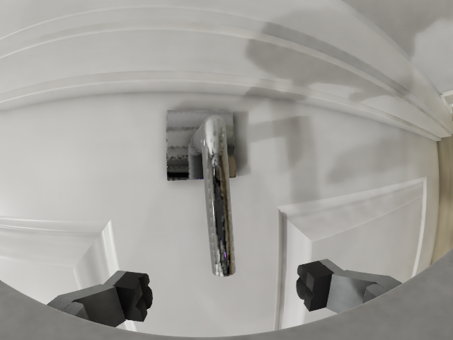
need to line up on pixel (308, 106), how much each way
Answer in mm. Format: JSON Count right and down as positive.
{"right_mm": 117, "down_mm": -139}
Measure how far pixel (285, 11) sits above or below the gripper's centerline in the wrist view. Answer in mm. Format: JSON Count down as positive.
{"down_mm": -181}
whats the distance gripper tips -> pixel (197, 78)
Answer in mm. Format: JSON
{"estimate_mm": 166}
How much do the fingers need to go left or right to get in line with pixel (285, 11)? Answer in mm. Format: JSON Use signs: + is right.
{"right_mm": 51}
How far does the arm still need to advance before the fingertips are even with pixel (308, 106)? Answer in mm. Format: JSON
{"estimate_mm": 147}
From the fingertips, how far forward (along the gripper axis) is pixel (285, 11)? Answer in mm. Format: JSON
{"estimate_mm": 32}
